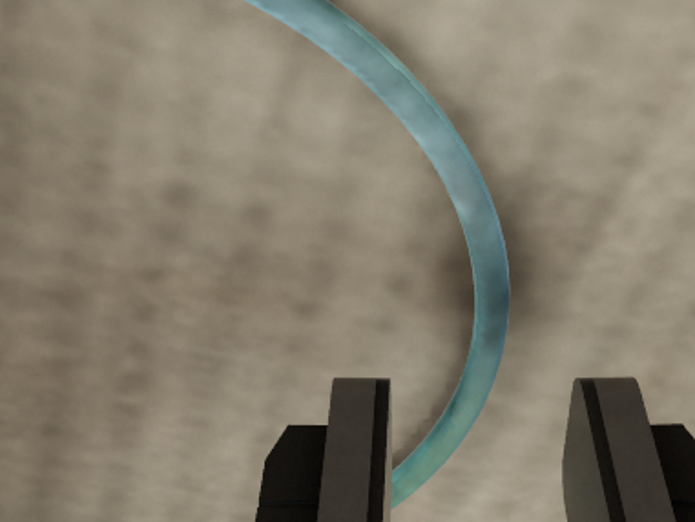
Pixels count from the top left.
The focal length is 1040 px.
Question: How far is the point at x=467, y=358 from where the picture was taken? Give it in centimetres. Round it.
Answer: roughly 16 centimetres

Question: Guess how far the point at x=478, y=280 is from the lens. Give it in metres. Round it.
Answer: roughly 0.14 metres

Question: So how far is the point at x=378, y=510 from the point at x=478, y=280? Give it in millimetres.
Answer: roughly 44 millimetres

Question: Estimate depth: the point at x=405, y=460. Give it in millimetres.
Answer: roughly 173 millimetres

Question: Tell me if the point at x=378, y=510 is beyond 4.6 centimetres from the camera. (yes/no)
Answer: yes

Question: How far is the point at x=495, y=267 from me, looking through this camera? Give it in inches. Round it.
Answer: roughly 6 inches

